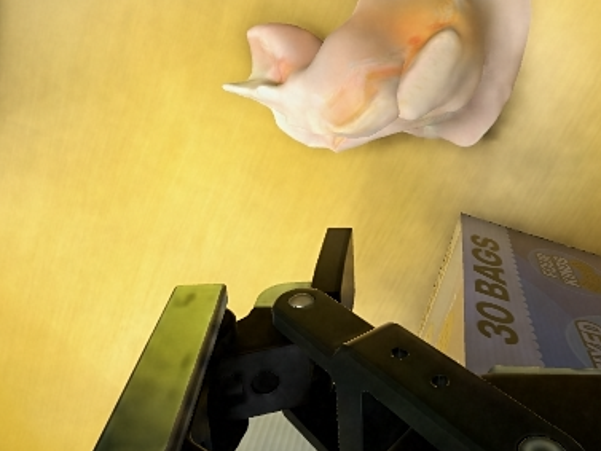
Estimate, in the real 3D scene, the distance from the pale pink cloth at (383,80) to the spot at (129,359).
15.8 inches

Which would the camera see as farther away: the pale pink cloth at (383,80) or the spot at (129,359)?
The spot at (129,359)

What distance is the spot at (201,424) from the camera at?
3.7 inches

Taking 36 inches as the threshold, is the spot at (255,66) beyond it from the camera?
No

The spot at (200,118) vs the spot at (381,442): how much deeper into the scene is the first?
15.2 inches

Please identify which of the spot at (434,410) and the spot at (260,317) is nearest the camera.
The spot at (434,410)

